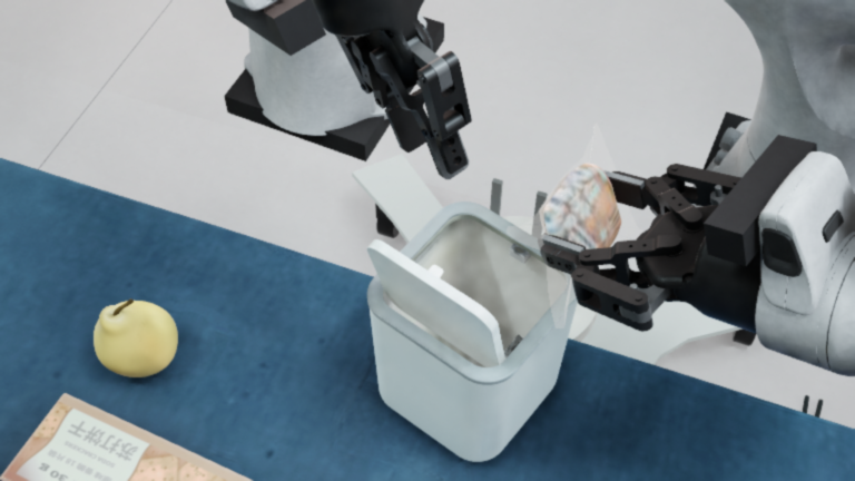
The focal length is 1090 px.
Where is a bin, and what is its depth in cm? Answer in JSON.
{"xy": [483, 382], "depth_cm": 81.2}
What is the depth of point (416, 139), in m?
0.79
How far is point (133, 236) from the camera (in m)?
1.09
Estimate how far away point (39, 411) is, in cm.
98.0
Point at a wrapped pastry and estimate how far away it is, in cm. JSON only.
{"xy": [578, 193], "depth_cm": 76.4}
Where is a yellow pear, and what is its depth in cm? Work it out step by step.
Pixel: (147, 345)
Opposite edges: (94, 330), (176, 347)
Span in the image = √((176 − 94)² + (347 − 330)²) = 84 px
Real span ≈ 7.4 cm
Depth = focal length × real span / span in the image = 1090 × 7.4 / 84 = 96.0 cm
